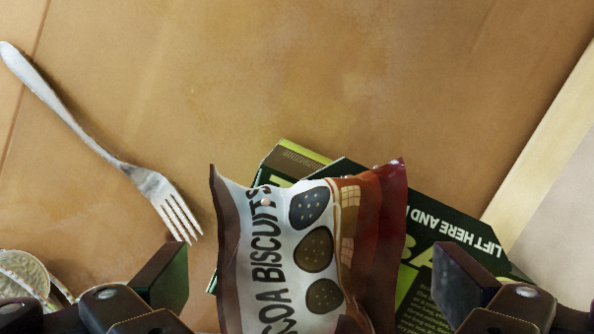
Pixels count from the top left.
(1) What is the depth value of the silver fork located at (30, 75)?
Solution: 252 millimetres
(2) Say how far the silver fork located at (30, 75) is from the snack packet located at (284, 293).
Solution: 223 millimetres
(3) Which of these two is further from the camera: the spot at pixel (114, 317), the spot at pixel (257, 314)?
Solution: the spot at pixel (257, 314)
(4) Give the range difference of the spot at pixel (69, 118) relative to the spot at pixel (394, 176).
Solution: 93 millimetres
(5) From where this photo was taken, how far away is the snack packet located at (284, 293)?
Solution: 143 millimetres
